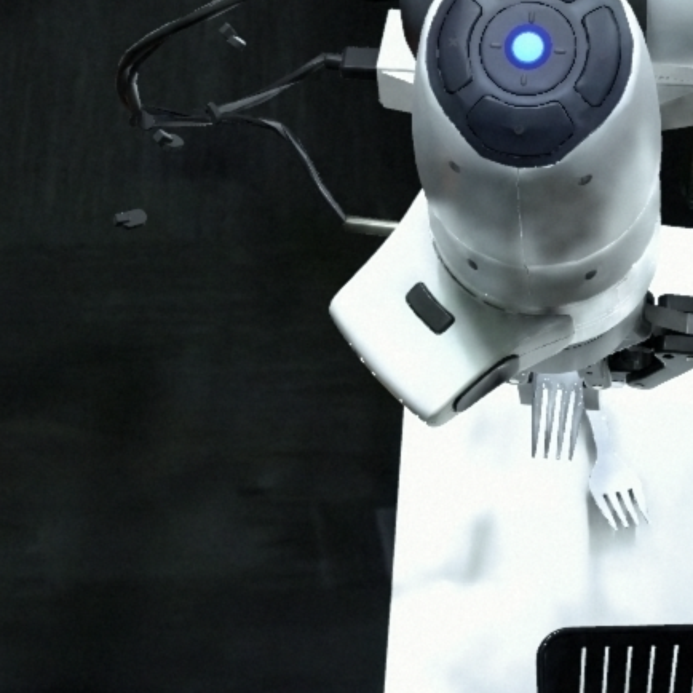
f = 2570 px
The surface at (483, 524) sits 126.8 cm from the camera.
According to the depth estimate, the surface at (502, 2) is 84.8 cm from the camera.
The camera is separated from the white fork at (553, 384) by 117.0 cm.
